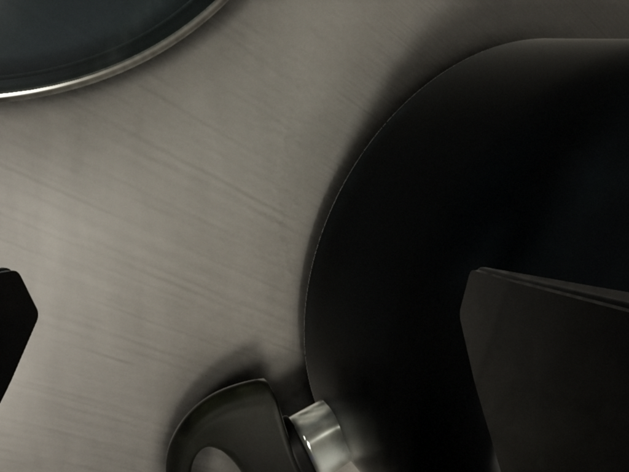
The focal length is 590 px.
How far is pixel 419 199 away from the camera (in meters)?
0.20

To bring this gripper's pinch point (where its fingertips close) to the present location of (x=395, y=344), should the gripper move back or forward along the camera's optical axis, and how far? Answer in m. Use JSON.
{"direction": "forward", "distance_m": 0.095}

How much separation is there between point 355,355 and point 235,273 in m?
0.06

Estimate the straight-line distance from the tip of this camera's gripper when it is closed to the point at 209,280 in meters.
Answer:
0.15

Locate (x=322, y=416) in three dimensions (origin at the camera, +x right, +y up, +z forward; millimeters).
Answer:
(3, -75, 247)

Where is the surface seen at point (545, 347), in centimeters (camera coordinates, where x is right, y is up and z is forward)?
(2.6, -1.3, 6.7)

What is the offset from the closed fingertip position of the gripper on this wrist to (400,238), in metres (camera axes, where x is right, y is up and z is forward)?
(0.041, 0.008, 0.103)

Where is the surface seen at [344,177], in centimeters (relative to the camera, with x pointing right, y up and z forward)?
(1.3, 2.5, 25.5)

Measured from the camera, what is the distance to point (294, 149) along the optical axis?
9.53 inches

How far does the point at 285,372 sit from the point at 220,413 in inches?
1.69

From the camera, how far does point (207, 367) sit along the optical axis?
0.25 metres

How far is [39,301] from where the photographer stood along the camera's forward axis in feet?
0.71

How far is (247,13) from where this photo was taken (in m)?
0.22

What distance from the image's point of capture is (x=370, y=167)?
23.5 cm

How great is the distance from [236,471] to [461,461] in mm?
128

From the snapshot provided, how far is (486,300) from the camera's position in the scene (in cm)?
8.7

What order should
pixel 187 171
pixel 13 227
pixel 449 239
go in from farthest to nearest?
pixel 187 171 > pixel 13 227 > pixel 449 239

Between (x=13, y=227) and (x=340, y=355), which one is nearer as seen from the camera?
(x=13, y=227)

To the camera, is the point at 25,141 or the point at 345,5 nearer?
the point at 25,141

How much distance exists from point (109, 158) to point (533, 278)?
0.17 m

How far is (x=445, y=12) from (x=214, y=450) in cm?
21.6

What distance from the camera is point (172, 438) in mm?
244

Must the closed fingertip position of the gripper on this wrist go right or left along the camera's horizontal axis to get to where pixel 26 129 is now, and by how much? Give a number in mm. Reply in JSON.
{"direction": "left", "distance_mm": 85}

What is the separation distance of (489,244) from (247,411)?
119mm

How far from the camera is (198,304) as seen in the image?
24.2 cm

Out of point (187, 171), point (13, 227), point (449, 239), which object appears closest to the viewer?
point (449, 239)
